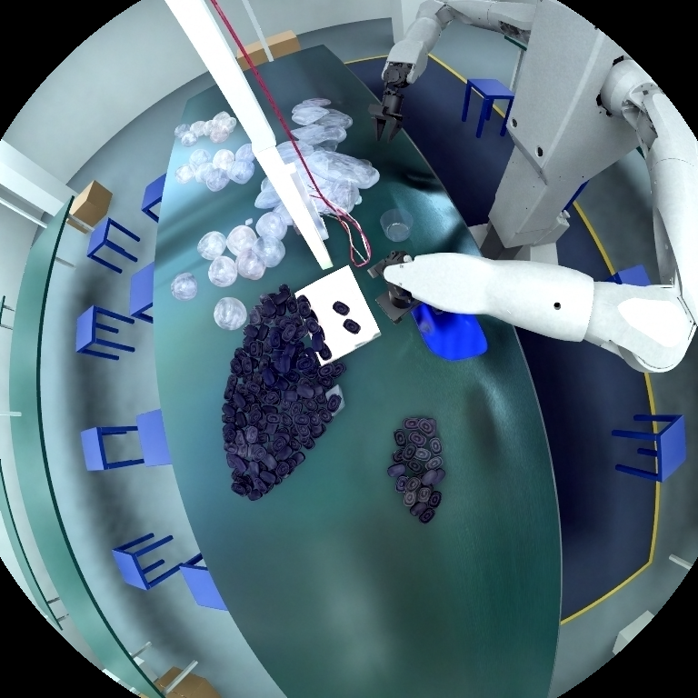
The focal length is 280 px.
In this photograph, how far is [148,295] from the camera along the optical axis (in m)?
1.333

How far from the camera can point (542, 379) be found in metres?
1.344

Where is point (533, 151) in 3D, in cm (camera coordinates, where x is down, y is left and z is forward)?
(-49.1, -45.7, 46.6)

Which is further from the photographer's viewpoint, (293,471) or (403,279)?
(293,471)

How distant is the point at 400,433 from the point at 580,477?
1492mm

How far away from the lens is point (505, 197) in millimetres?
769

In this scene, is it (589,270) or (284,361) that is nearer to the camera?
(284,361)

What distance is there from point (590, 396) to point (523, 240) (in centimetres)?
116.0

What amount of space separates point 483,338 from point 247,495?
832 mm

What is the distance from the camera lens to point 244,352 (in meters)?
0.795

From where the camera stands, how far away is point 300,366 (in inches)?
29.31

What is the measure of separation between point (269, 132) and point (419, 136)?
2.104 meters

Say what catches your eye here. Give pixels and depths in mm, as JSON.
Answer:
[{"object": "clear plastic cup", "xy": [391, 224], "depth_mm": 820}, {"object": "translucent rounded container", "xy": [230, 313], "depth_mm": 761}, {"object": "white sheet", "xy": [337, 338], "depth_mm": 771}]

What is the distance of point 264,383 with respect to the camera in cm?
77.1

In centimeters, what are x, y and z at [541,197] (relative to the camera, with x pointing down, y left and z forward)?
(-43.7, -55.5, 59.1)

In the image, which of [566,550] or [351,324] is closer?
[351,324]

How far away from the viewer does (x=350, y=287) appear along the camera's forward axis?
79.1 cm

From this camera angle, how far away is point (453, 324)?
732mm
